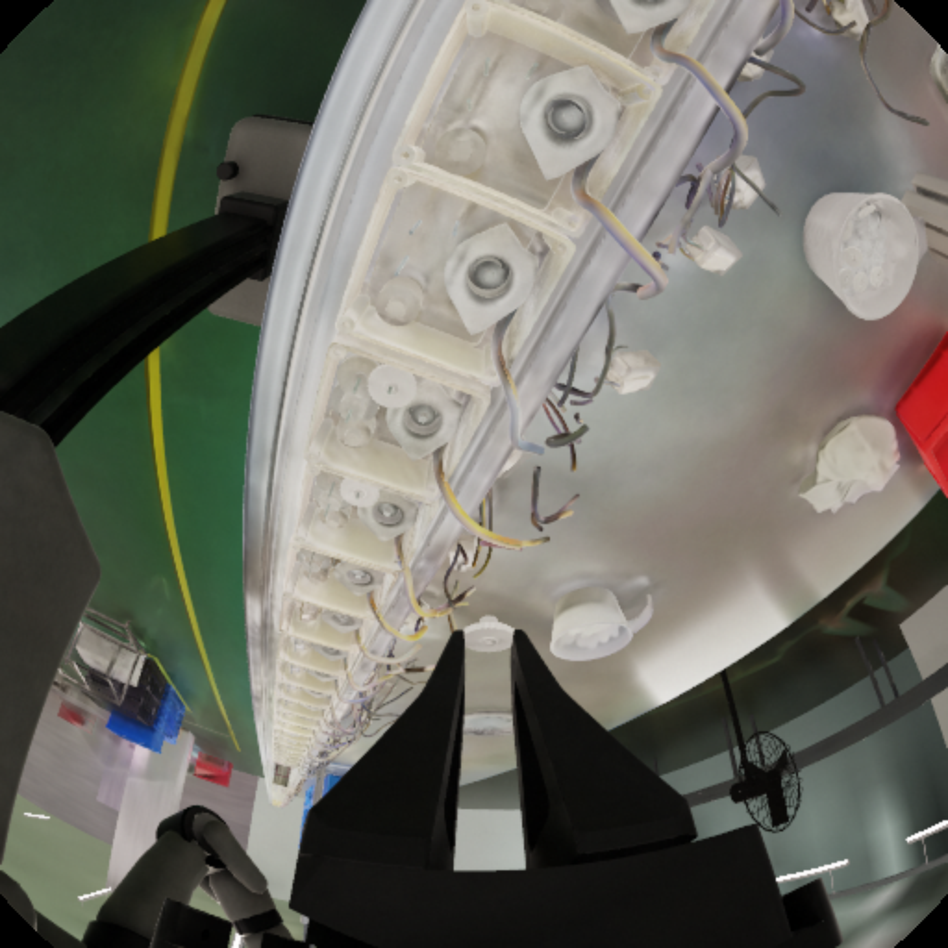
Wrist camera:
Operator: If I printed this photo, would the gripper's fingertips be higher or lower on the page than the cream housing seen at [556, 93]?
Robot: lower
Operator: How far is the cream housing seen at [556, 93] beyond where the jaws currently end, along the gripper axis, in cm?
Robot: about 2.3 centimeters
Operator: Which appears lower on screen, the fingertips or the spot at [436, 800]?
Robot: the spot at [436, 800]
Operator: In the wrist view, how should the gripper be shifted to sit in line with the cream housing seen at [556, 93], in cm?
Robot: right: 1.6 centimeters, up: 15.0 centimeters
